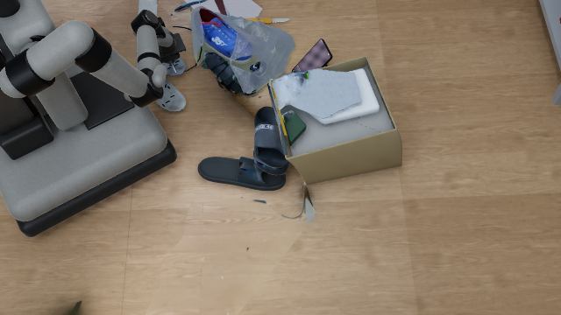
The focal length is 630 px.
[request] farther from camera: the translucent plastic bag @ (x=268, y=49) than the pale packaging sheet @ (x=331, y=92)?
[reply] yes
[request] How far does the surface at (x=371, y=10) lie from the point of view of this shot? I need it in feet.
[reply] 7.3 ft
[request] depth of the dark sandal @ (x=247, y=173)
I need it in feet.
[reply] 6.1 ft
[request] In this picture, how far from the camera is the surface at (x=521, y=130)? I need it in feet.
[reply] 6.5 ft
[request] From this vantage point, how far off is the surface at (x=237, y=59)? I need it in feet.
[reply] 6.9 ft
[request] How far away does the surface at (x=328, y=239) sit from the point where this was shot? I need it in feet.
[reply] 6.0 ft
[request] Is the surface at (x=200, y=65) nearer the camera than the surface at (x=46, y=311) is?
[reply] no
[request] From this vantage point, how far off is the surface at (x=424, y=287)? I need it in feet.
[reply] 5.7 ft
